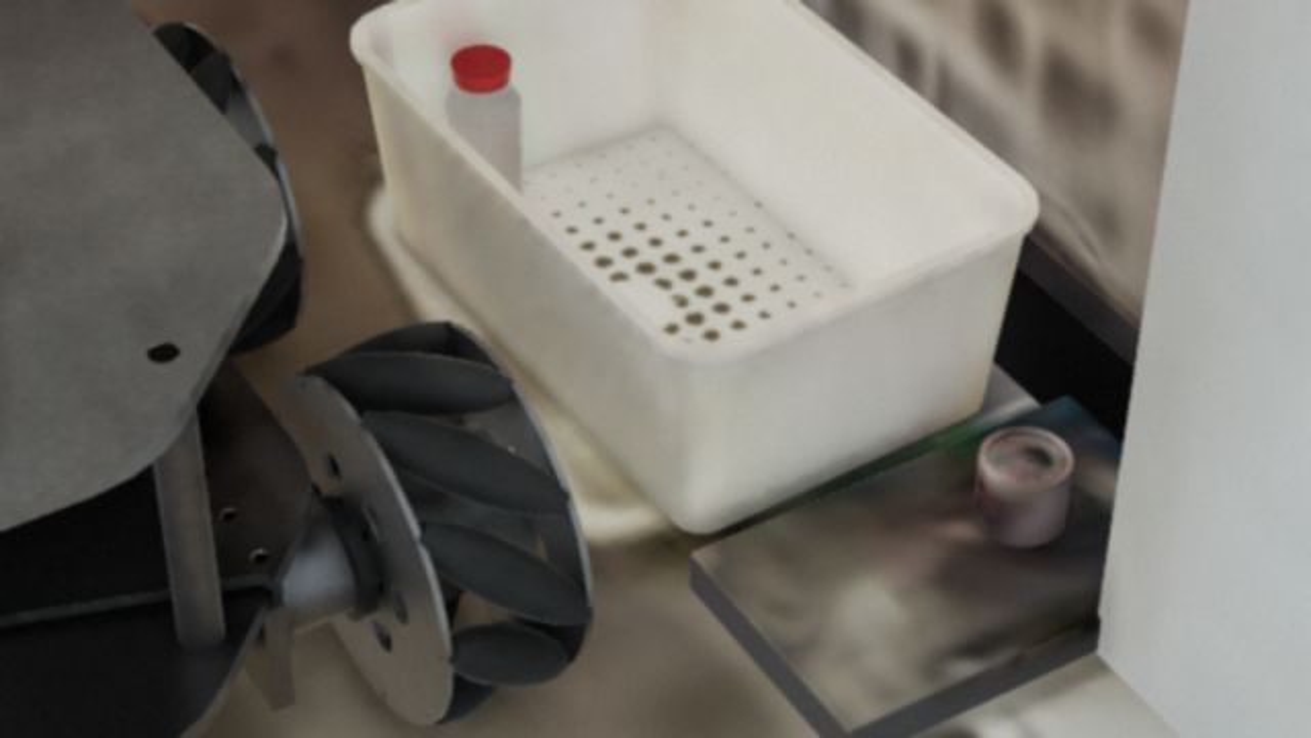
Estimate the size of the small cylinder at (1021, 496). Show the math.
True span ~ 6.2 cm
Opposite edges: (1016, 547), (1029, 426)
Span in the image = sqrt((1029 - 1016)**2 + (547 - 426)**2) = 122 px
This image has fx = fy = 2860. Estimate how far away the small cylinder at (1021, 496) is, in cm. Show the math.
Distance from the camera = focal length * true span / span in the image = 2860 * 6.2 / 122 = 145.3 cm
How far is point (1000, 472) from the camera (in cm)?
143.9
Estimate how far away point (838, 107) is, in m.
1.615
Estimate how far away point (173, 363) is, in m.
1.118
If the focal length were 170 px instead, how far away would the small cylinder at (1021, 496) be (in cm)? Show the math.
Distance from the camera = focal length * true span / span in the image = 170 * 6.2 / 122 = 8.6 cm
